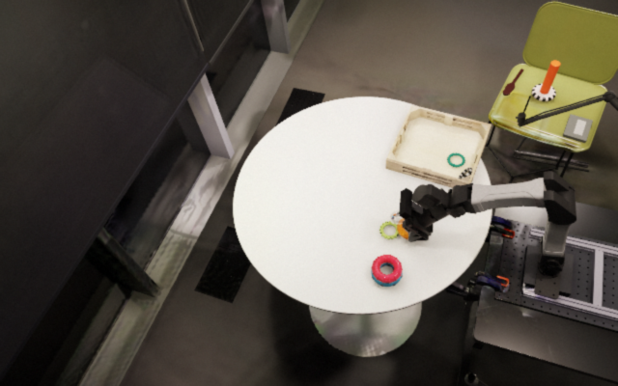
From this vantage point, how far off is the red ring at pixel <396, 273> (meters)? About 1.49 m
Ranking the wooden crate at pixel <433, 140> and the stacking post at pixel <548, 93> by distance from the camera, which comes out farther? The stacking post
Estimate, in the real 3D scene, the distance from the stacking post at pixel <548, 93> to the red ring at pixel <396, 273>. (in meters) About 1.34 m
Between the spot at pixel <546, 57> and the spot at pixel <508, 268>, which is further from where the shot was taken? The spot at pixel <546, 57>
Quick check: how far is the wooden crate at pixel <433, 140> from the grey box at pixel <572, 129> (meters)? About 0.77 m
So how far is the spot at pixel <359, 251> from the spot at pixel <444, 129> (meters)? About 0.60 m
